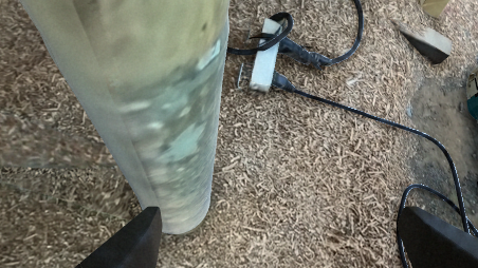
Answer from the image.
The distance from the fingertips to the spot at (349, 168) is 14in.
For alignment with the spot at (4, 262), the direction of travel is left.
Taken left-right from the claw, the black cord at (465, 228) is located 11in right.
The gripper's vertical error to the black cord at (465, 228), expressed in its own frame, is 8in down.
In this image, the black electrical plug at (286, 45) sits on the gripper's right.
Straight-line range from the fingertips to the white power strip at (255, 88): 14in.
